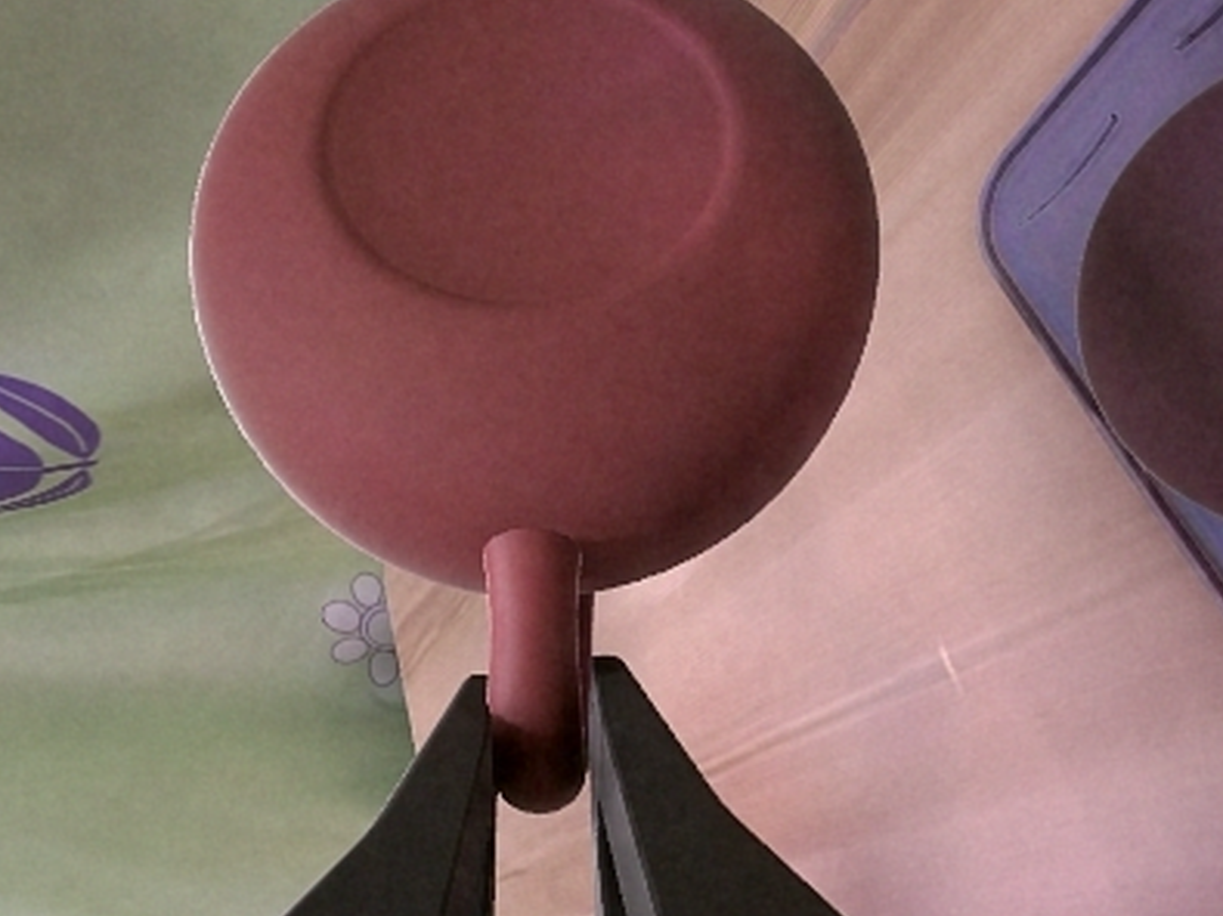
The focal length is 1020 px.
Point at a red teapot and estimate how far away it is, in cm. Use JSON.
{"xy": [524, 187], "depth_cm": 10.2}
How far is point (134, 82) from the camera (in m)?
0.319
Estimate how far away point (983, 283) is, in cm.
27.1
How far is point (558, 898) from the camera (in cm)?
52.5
